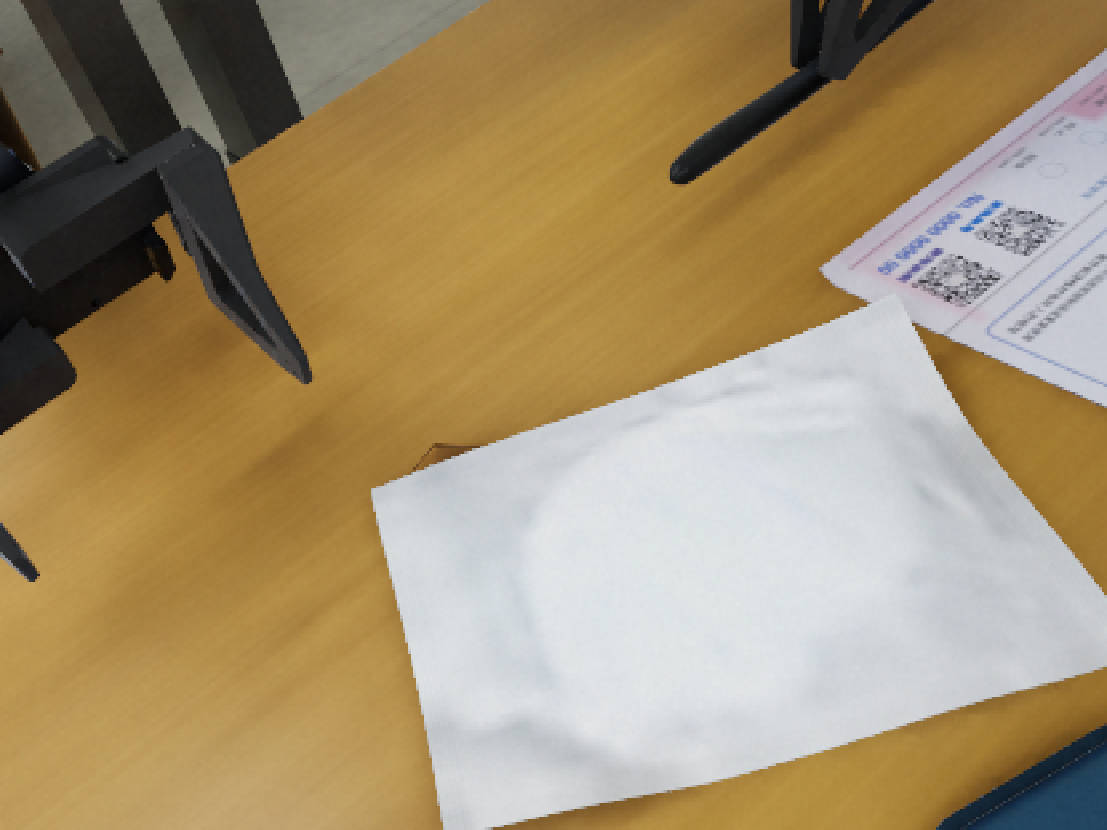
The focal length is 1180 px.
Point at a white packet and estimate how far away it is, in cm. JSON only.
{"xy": [686, 596], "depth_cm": 34.8}
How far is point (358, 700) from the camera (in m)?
0.37
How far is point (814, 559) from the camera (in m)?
0.34
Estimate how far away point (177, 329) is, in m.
0.54
